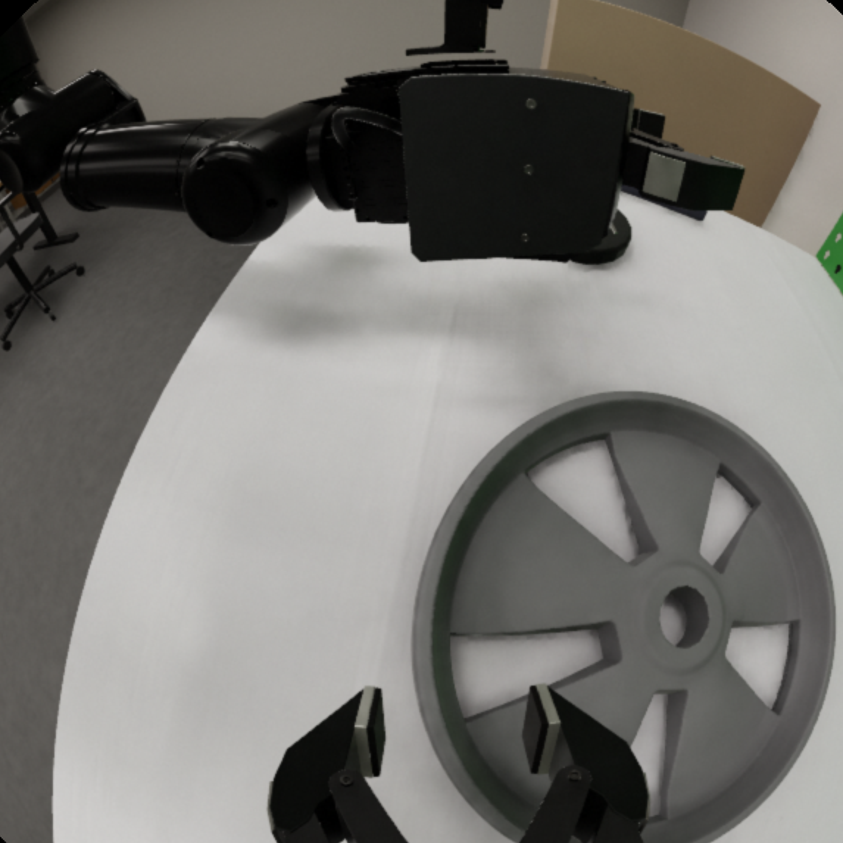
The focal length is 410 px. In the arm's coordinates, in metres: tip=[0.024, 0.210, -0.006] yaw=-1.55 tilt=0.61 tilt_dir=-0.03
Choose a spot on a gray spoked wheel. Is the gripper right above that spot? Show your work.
Gray spoked wheel: pixel (509, 568)
Going straight down, the gripper lands at: (443, 692)
Gap right in the image ≈ 0.037 m
Gap up in the image ≈ 0.063 m
Image right, in the arm's axes = (cos(yaw), sin(yaw)) = (cos(-1.55), sin(-1.55)) = (0.021, -1.000)
Image up, in the arm's axes = (-sin(yaw), cos(yaw)) = (1.000, 0.021)
Move = gap right × image right + gap up × image up = 0.037 × (0.021, -1.000) + 0.063 × (1.000, 0.021) = (0.064, -0.036) m
Goal = tip + move = (0.024, 0.210) + (0.064, -0.036) = (0.088, 0.174) m
Length of the move = √(0.064² + (-0.036)²) = 0.073 m
Lined up (within 0.02 m)? 0.073 ≥ 0.02, so no
